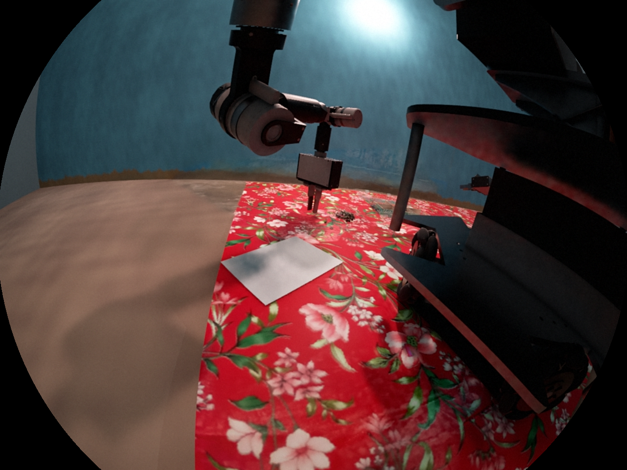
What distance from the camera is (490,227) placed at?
0.282m

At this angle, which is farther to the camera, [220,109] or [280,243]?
[280,243]

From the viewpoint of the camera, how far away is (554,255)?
0.171 meters

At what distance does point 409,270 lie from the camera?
0.772ft

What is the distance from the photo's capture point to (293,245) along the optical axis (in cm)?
50.8

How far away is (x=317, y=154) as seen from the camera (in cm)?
60.8

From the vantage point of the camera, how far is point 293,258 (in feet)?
1.490

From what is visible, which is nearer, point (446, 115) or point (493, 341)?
point (493, 341)

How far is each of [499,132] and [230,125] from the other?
0.333 metres

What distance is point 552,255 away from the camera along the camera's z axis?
0.571 feet

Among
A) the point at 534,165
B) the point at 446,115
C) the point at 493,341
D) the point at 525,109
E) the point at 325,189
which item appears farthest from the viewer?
the point at 325,189

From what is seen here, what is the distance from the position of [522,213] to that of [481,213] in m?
0.080

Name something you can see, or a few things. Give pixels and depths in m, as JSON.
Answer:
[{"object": "white paper sheet", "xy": [297, 257], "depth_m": 0.461}, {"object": "clear compartment box", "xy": [379, 205], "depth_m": 0.855}]

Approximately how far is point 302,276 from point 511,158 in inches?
17.07

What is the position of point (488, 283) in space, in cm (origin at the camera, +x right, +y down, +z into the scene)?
(23.7, 6.6, 22.3)

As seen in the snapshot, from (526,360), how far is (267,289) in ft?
1.212

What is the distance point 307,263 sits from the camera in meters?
0.445

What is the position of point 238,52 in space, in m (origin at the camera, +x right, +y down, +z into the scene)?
(-0.100, -0.243, 0.207)
